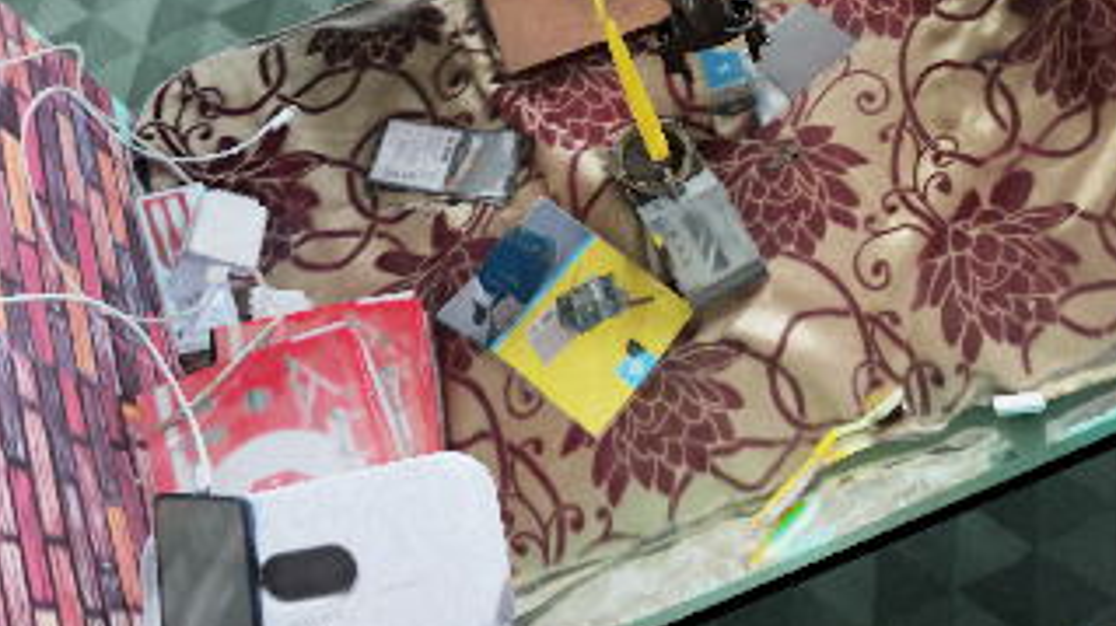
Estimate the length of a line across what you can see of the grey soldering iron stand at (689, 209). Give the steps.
Actual size ≈ 7.1 cm
Endpoints: (647, 233), (723, 191)
Size in the image = √((723 − 647)² + (233 − 191)²) = 87 px
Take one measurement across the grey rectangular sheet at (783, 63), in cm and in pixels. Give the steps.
Actual size ≈ 9.7 cm
Endpoints: (754, 90), (830, 21)
Size in the image = √((830 − 754)² + (90 − 21)²) = 103 px
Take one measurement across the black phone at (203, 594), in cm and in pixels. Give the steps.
Actual size ≈ 6.8 cm
Endpoints: (157, 598), (261, 590)
Size in the image = √((261 − 157)² + (598 − 590)²) = 104 px
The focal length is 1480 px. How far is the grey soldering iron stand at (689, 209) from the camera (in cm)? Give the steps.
Distance = focal length × actual size / size in the image = 1480 × 7.1 / 87 = 120.8 cm
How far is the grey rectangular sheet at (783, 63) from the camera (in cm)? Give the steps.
Distance = focal length × actual size / size in the image = 1480 × 9.7 / 103 = 139.4 cm
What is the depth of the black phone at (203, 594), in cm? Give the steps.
Distance = focal length × actual size / size in the image = 1480 × 6.8 / 104 = 96.8 cm
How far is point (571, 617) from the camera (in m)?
1.17
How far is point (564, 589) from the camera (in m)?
1.18
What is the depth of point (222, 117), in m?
1.39
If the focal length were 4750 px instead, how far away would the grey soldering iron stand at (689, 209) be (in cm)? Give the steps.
Distance = focal length × actual size / size in the image = 4750 × 7.1 / 87 = 387.6 cm
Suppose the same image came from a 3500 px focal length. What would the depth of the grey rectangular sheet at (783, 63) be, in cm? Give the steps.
Distance = focal length × actual size / size in the image = 3500 × 9.7 / 103 = 329.6 cm
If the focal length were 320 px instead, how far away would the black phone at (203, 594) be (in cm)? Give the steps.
Distance = focal length × actual size / size in the image = 320 × 6.8 / 104 = 20.9 cm
